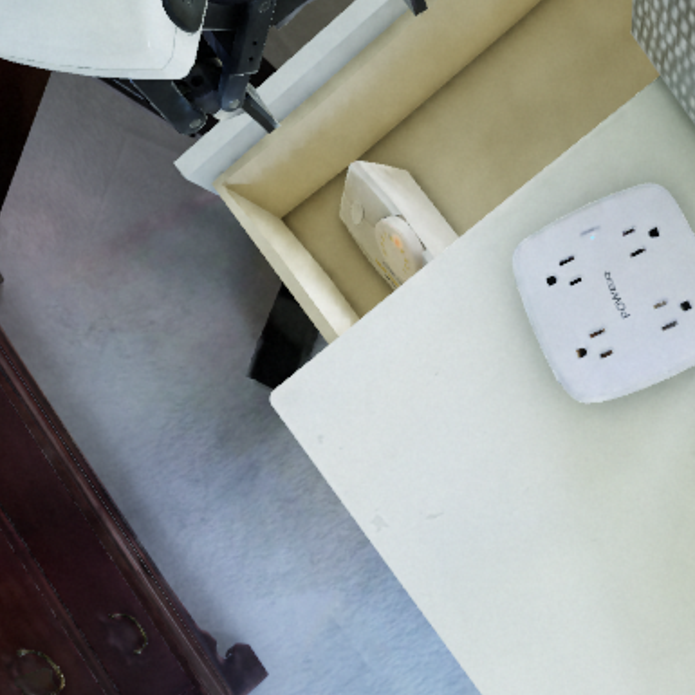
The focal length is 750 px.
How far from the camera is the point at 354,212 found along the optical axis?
0.658 m

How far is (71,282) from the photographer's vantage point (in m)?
1.418

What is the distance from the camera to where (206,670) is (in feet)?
3.770

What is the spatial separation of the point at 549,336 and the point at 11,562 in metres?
0.867

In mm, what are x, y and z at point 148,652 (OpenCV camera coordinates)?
(-280, 445, 1104)

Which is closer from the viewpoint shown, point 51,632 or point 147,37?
point 147,37

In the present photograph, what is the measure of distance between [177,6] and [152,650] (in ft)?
3.528

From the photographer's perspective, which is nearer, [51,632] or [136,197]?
[51,632]

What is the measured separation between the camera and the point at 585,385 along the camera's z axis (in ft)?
1.355

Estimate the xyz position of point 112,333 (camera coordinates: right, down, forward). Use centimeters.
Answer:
(-39.0, -1.6, 138.3)

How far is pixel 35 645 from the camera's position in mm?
966

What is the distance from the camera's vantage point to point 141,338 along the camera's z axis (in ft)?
4.471

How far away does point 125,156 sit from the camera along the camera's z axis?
4.587 feet

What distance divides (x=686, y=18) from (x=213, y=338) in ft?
3.409

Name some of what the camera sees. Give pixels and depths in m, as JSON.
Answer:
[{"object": "white power strip", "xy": [607, 289], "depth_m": 0.413}]

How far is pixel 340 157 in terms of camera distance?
687 millimetres

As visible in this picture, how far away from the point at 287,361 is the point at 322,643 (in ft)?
1.550
